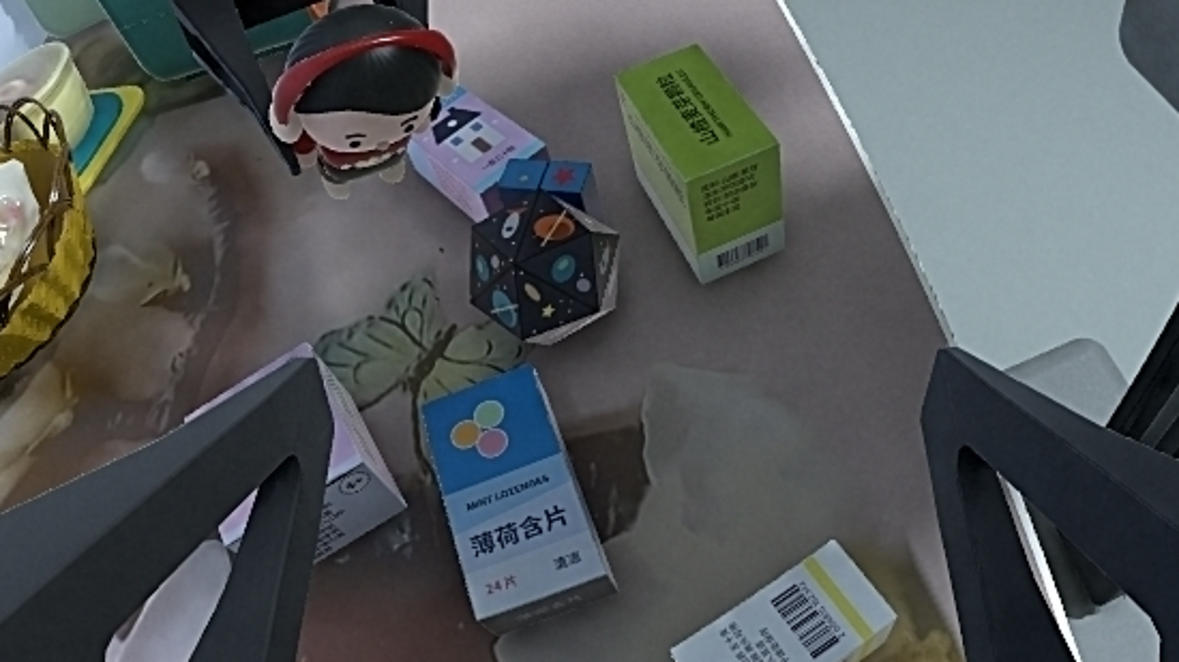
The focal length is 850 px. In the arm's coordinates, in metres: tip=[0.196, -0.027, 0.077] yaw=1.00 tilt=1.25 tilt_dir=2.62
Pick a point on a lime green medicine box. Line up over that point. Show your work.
Lime green medicine box: pixel (734, 215)
Going straight down, the gripper lands at: (715, 651)
Gap right in the picture ≈ 0.021 m
Gap up in the picture ≈ 0.181 m
Picture right, in the arm's axes = (cos(yaw), sin(yaw)) = (cos(1.00), sin(1.00)) = (0.540, 0.841)
Picture up, in the arm's axes = (-sin(yaw), cos(yaw)) = (-0.841, 0.540)
Move = gap right × picture right + gap up × picture up = 0.021 × (0.540, 0.841) + 0.181 × (-0.841, 0.540) = (-0.141, 0.115) m
New position = tip + move = (0.196, -0.027) + (-0.141, 0.115) = (0.055, 0.088) m
Length of the move = √((-0.141)² + 0.115²) = 0.182 m
Lined up before the move (within 0.02 m)? 0.182 ≥ 0.02, so no
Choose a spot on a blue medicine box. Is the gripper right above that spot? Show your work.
Blue medicine box: pixel (494, 498)
Going straight down, the gripper lands at: (715, 651)
Gap right in the picture ≈ -0.081 m
Gap up in the picture ≈ 0.067 m
Picture right, in the arm's axes = (cos(yaw), sin(yaw)) = (cos(1.00), sin(1.00)) = (0.540, 0.841)
Picture up, in the arm's axes = (-sin(yaw), cos(yaw)) = (-0.841, 0.540)
Move = gap right × picture right + gap up × picture up = -0.081 × (0.540, 0.841) + 0.067 × (-0.841, 0.540) = (-0.100, -0.032) m
New position = tip + move = (0.196, -0.027) + (-0.100, -0.032) = (0.096, -0.059) m
Length of the move = √((-0.100)² + (-0.032)²) = 0.105 m
Lined up (within 0.02 m)? 0.105 ≥ 0.02, so no
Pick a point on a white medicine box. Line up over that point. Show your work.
White medicine box: pixel (774, 622)
Going straight down, the gripper lands at: (715, 651)
Gap right in the picture ≈ 0.019 m
Gap up in the picture ≈ 0.009 m
Picture right, in the arm's axes = (cos(yaw), sin(yaw)) = (cos(1.00), sin(1.00)) = (0.540, 0.841)
Picture up, in the arm's axes = (-sin(yaw), cos(yaw)) = (-0.841, 0.540)
Move = gap right × picture right + gap up × picture up = 0.019 × (0.540, 0.841) + 0.009 × (-0.841, 0.540) = (0.003, 0.021) m
New position = tip + move = (0.196, -0.027) + (0.003, 0.021) = (0.199, -0.006) m
Length of the move = √(0.003² + 0.021²) = 0.021 m
Lined up before the move (within 0.02 m)? 0.021 ≥ 0.02, so no
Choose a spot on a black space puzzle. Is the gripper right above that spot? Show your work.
Black space puzzle: pixel (519, 275)
Going straight down, the gripper lands at: (715, 651)
Gap right in the picture ≈ -0.066 m
Gap up in the picture ≈ 0.150 m
Picture right, in the arm's axes = (cos(yaw), sin(yaw)) = (cos(1.00), sin(1.00)) = (0.540, 0.841)
Picture up, in the arm's axes = (-sin(yaw), cos(yaw)) = (-0.841, 0.540)
Move = gap right × picture right + gap up × picture up = -0.066 × (0.540, 0.841) + 0.150 × (-0.841, 0.540) = (-0.162, 0.025) m
New position = tip + move = (0.196, -0.027) + (-0.162, 0.025) = (0.034, -0.002) m
Length of the move = √((-0.162)² + 0.025²) = 0.164 m
Lined up (within 0.02 m)? 0.164 ≥ 0.02, so no
